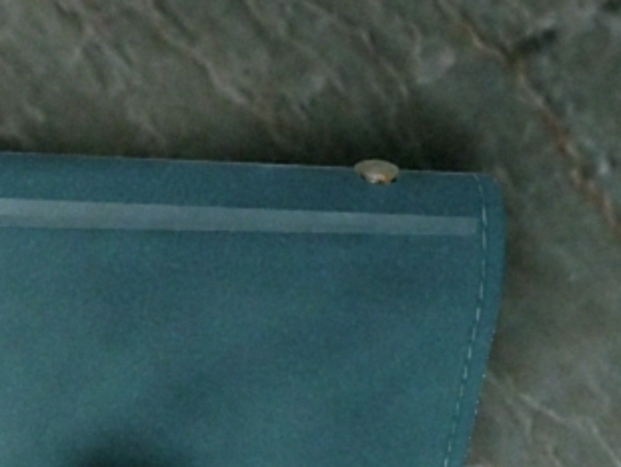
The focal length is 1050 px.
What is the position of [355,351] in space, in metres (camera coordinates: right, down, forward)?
(0.006, 0.017, 0.153)

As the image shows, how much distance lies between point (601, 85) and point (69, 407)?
93mm

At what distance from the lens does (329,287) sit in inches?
5.87

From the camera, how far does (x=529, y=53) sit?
0.541ft

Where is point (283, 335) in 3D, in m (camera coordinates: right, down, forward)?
(-0.004, 0.015, 0.150)

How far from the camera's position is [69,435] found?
0.493 ft

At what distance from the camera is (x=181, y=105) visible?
158 mm

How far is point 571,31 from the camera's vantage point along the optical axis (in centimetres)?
16.5

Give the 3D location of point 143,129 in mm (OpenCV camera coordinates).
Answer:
(-25, -16, 159)

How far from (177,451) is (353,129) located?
2.19 inches

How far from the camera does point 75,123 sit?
0.513ft

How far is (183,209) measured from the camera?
14.4 centimetres

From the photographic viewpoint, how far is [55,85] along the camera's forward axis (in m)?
0.15

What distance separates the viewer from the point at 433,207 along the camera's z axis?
153 mm
